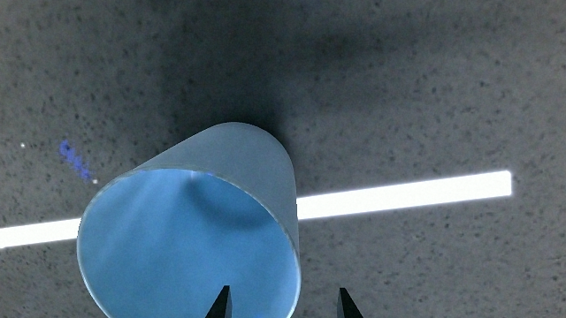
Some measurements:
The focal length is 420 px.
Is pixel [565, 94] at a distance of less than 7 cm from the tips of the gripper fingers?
no
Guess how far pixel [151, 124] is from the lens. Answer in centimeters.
22
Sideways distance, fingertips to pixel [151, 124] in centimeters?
left: 7
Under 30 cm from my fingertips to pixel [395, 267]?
yes
